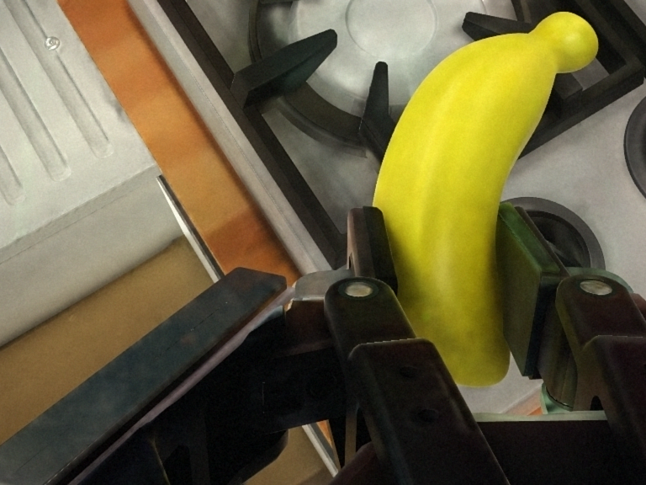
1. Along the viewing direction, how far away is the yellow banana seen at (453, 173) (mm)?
Approx. 155 millimetres
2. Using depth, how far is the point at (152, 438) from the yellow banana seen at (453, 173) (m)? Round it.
Approx. 0.09 metres
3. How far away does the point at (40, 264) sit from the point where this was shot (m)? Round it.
Approx. 0.31 metres
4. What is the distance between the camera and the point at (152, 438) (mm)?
Approx. 92 millimetres
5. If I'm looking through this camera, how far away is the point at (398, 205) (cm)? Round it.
Approx. 16 centimetres
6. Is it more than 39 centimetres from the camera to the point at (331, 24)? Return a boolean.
False
